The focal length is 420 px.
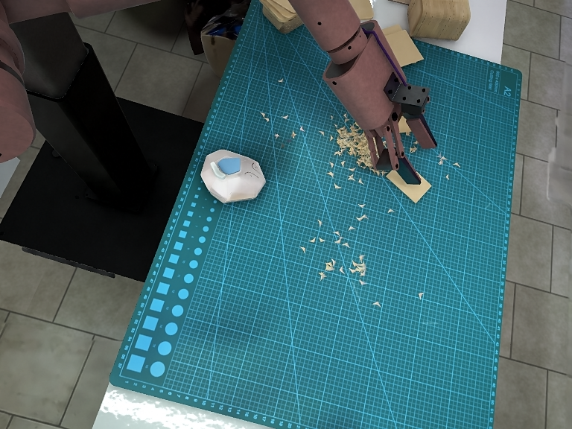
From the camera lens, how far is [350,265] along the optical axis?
54.6 cm

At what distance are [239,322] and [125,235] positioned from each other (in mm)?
887

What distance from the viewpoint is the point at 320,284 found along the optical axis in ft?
1.749

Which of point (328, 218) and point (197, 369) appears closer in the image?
point (197, 369)

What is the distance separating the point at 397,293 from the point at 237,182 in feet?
0.824

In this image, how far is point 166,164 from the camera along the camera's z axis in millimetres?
1364

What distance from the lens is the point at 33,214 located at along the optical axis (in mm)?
1266

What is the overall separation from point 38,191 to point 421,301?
3.999 feet

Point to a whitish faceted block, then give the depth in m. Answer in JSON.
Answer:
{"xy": [241, 180], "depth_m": 0.529}

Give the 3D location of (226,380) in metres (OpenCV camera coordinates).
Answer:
(-0.069, 0.194, 0.485)

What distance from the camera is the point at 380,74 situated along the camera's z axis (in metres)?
0.453

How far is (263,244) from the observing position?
54.1cm

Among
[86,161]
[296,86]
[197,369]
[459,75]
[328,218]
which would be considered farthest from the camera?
[86,161]

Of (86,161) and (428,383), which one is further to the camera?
(86,161)

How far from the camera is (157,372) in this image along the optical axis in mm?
479

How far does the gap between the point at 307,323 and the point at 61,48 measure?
63.1 cm

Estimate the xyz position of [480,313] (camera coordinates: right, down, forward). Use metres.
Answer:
(0.255, 0.129, 0.545)

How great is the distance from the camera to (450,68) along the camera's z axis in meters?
0.668
